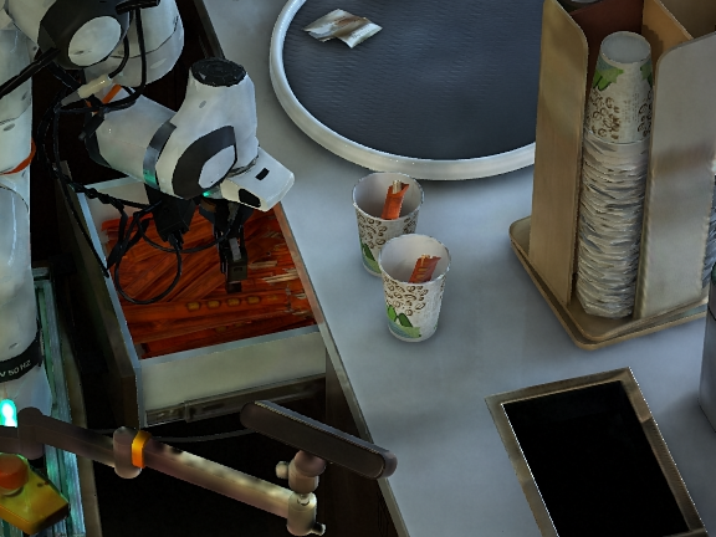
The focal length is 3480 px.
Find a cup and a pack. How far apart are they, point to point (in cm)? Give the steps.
Cup: pixel (627, 93), depth ≈ 403.6 cm
Pack: pixel (190, 307), depth ≈ 453.0 cm
Gap in the image plane ≈ 57.3 cm
Depth gap = 453.0 - 403.6 = 49.4 cm
Total distance = √(gap in the image plane² + depth gap²) = √(57.3² + 49.4²) = 75.7 cm
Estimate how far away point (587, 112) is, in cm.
409.6
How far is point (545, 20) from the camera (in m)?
4.082
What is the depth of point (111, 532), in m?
5.236
